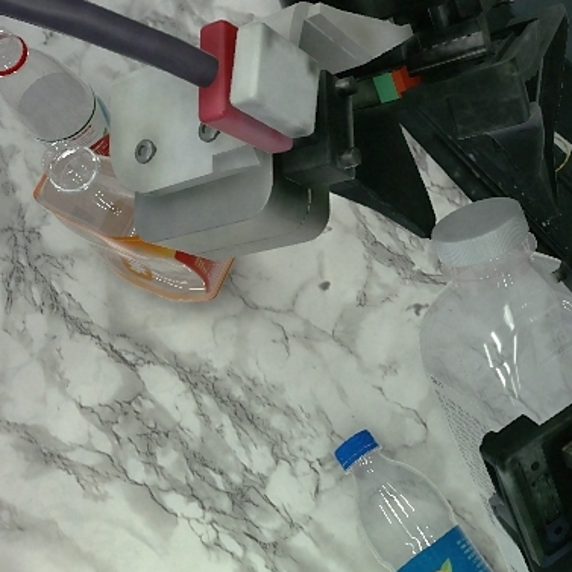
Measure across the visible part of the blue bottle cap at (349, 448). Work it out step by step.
Physical span ≈ 3.0 cm
Edge pixels: (336, 459), (370, 433)
Span in pixels = √((370 − 336)² + (459 − 433)²) = 43 px
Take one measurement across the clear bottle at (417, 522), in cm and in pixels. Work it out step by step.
Physical span ≈ 6.1 cm
Edge pixels: (373, 552), (449, 502)
Span in pixels = √((449 − 373)² + (552 − 502)²) = 91 px
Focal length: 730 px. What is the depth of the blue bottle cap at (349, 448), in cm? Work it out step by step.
Depth = focal length × physical span ÷ span in pixels = 730 × 3.0 ÷ 43 = 50.9 cm
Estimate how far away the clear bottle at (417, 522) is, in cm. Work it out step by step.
Depth = focal length × physical span ÷ span in pixels = 730 × 6.1 ÷ 91 = 48.9 cm
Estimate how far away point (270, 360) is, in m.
0.59
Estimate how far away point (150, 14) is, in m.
0.69
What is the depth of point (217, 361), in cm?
58.9
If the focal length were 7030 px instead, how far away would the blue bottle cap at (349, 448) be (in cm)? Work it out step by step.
Depth = focal length × physical span ÷ span in pixels = 7030 × 3.0 ÷ 43 = 490.5 cm
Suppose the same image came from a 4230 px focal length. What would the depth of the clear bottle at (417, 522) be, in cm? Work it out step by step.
Depth = focal length × physical span ÷ span in pixels = 4230 × 6.1 ÷ 91 = 283.5 cm
